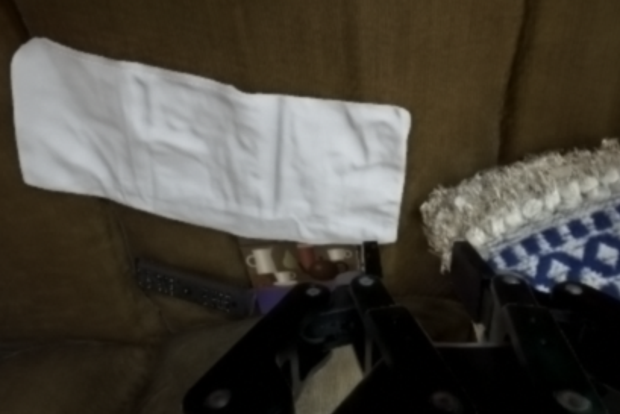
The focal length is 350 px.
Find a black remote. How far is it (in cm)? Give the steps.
Location: (182, 288)
Edge pixels: (135, 271), (254, 305)
Size in the image = √((254 − 135)² + (305 − 271)²) = 124 px
Real size ≈ 17.6 cm
Depth = focal length × real size / size in the image = 350 × 17.6 / 124 = 49.7 cm
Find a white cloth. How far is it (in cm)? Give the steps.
Location: (300, 185)
Edge pixels: (13, 112), (402, 187)
Size in the image = √((402 − 13)² + (187 − 112)²) = 396 px
Real size ≈ 45.4 cm
Depth = focal length × real size / size in the image = 350 × 45.4 / 396 = 40.1 cm
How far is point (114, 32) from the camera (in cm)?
36.0
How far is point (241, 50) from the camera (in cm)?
35.7
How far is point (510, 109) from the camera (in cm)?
40.0
